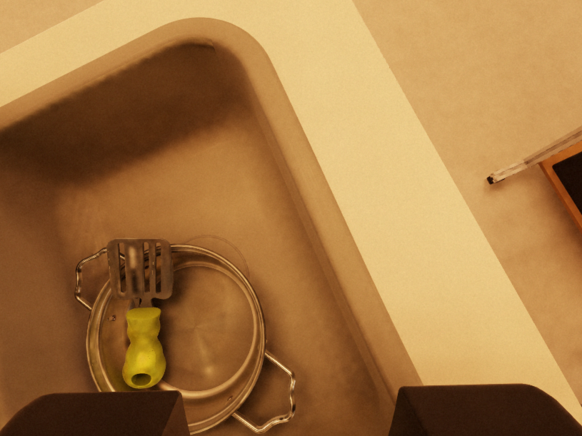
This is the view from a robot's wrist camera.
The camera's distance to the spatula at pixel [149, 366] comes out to 8 inches.
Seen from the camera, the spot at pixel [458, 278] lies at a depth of 6 inches.
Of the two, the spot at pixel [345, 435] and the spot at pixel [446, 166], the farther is the spot at pixel [446, 166].
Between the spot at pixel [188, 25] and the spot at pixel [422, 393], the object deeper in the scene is the spot at pixel [188, 25].
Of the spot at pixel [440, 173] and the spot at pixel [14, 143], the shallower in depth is the spot at pixel [440, 173].
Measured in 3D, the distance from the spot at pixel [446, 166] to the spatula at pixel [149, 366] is 31 inches.
